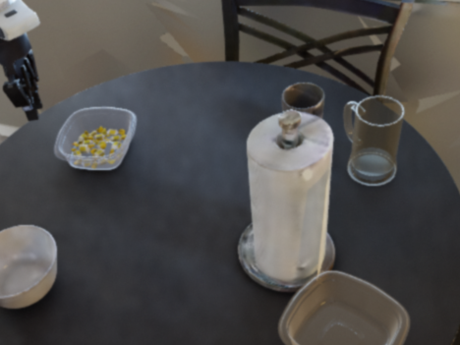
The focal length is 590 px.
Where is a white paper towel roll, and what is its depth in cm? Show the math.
Location: (295, 198)
Edge pixels: (250, 196), (329, 196)
Apparent size = 329 − 250 = 79 px
Real size ≈ 11.9 cm
Depth = focal length × real size / apparent size = 590 × 11.9 / 79 = 88.9 cm
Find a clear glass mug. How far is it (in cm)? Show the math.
Location: (373, 137)
Edge pixels: (373, 96), (373, 185)
Apparent size = 185 − 96 = 89 px
Real size ≈ 17.4 cm
Depth = focal length × real size / apparent size = 590 × 17.4 / 89 = 115.3 cm
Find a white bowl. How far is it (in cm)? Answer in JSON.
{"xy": [31, 272], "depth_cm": 112.2}
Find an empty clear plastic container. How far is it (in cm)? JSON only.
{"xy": [314, 322], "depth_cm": 98.4}
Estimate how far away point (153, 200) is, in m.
1.221
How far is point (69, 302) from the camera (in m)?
1.076
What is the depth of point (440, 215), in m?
1.100
